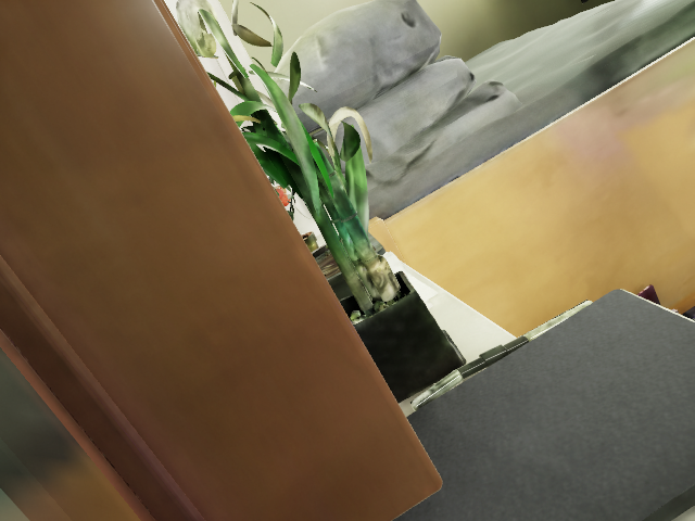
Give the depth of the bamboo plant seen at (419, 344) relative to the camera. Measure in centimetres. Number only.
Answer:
38.0
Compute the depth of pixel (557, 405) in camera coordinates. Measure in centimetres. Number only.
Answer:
29.6
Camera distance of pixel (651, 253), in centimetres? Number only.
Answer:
131.1
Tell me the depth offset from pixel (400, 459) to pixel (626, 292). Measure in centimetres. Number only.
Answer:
11.7
